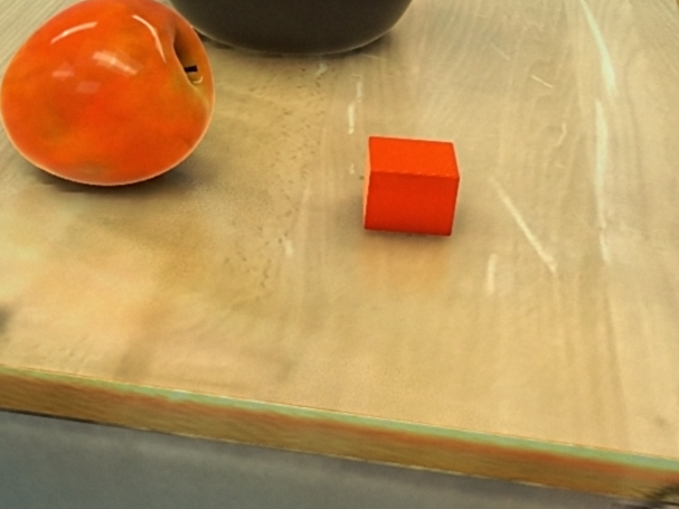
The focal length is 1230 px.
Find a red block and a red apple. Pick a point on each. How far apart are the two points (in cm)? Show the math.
Red block: at (408, 203), depth ~ 49.7 cm
Red apple: at (131, 79), depth ~ 47.8 cm
Gap in the image plane ~ 11.9 cm
Depth gap = 49.7 - 47.8 = 1.9 cm
Distance = sqrt(gap in the image plane**2 + depth gap**2) = sqrt(11.9**2 + 1.9**2) = 12.1 cm
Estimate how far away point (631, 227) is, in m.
0.53
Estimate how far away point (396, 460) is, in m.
0.41
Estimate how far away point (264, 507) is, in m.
0.43
